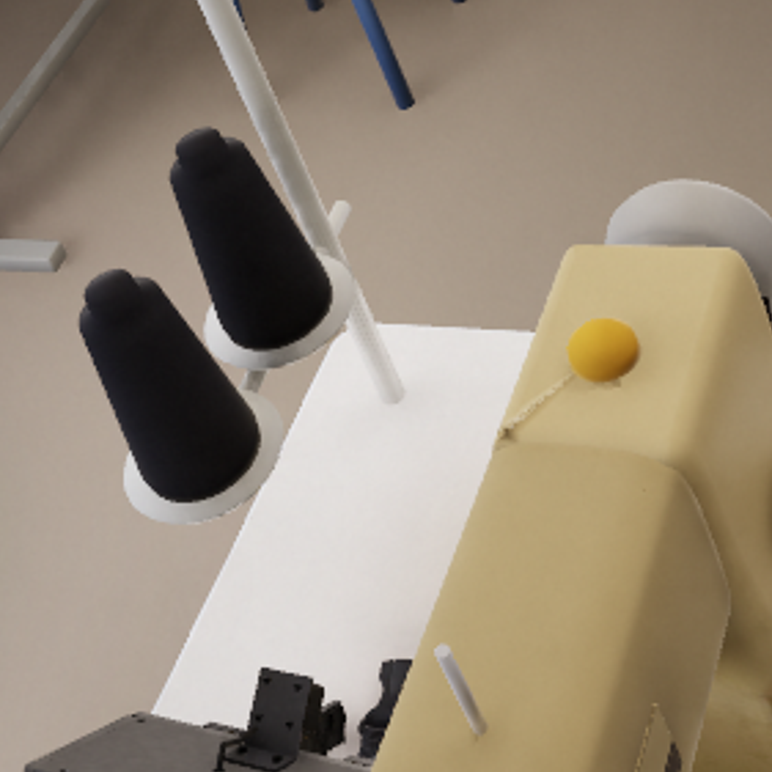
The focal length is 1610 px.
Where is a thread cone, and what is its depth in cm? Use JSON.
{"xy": [229, 185], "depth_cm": 78.9}
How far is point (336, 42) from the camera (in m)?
2.662
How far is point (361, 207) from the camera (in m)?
2.311
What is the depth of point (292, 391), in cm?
207.6
